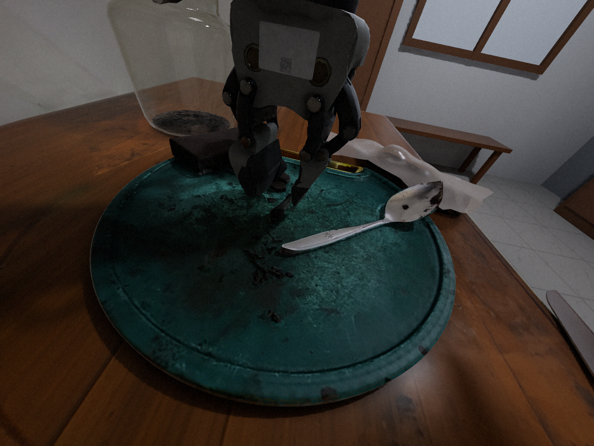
The distance from the camera to the surface at 448,349 comes out to 5.3 inches.
The dark brown block at 211,155 lies at roughly 8.9 inches from the camera.
From where the picture was taken, the metal spoon at 425,201 is about 8.6 inches away.
In camera coordinates, the knife at 568,323 has a depth of 6.4 inches.
In this image, the depth of the surface at 403,381 is roughly 4.6 inches.
Of the surface at 91,141 and the surface at 123,330, nearest the camera position is the surface at 123,330.
From the viewpoint of this photo, the surface at 24,371 is 3.8 inches away.
